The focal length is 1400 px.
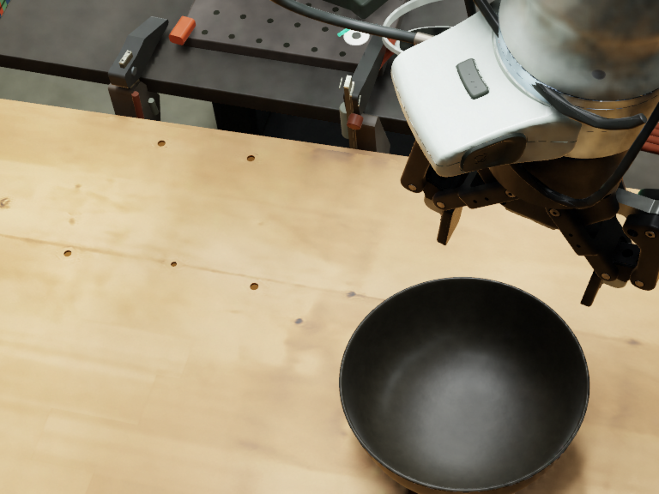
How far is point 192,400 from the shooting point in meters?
1.043

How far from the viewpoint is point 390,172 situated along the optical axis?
1.158 metres

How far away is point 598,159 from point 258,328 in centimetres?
45.3

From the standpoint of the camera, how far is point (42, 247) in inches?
44.84

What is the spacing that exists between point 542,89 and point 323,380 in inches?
18.22

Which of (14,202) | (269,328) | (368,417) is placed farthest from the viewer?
(14,202)

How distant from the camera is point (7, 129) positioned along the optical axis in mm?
1219

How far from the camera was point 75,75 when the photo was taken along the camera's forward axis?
1250 millimetres

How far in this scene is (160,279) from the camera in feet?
3.645

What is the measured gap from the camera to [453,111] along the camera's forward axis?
64.4 centimetres

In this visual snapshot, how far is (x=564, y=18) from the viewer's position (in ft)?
1.928

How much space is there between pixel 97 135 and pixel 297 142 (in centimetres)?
17.5

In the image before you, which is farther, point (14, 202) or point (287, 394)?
point (14, 202)

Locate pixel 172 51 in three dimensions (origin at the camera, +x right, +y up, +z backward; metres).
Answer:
(-0.139, 0.174, -1.241)

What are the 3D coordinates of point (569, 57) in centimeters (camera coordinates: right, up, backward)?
(10.4, 8.2, -61.0)

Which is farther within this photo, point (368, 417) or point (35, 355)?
point (35, 355)

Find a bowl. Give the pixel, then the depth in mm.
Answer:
[432, 368], 1034 mm

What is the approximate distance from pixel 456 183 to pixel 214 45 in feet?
1.601
